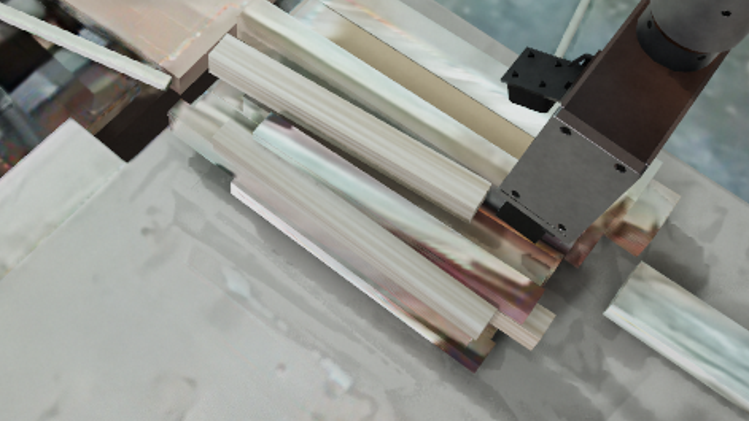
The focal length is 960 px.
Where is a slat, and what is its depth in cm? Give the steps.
Position in the image: (522, 293)
Edges: (259, 124), (534, 307)
Span in pixels = sqrt((534 - 259)**2 + (307 - 124)**2) = 330 px
Real span ~ 20.0 cm
Distance from the camera = focal length * real span / span in pixels = 960 * 20.0 / 330 = 58.2 cm
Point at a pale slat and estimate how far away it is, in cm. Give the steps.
Position in the image: (406, 164)
Edges: (214, 48), (481, 204)
Span in pixels = sqrt((481 - 214)**2 + (204 - 48)**2) = 309 px
Real span ~ 20.0 cm
Distance from the camera = focal length * real span / span in pixels = 960 * 20.0 / 309 = 62.1 cm
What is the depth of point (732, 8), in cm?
37.1
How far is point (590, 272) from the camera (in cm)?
63.7
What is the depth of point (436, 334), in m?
0.60
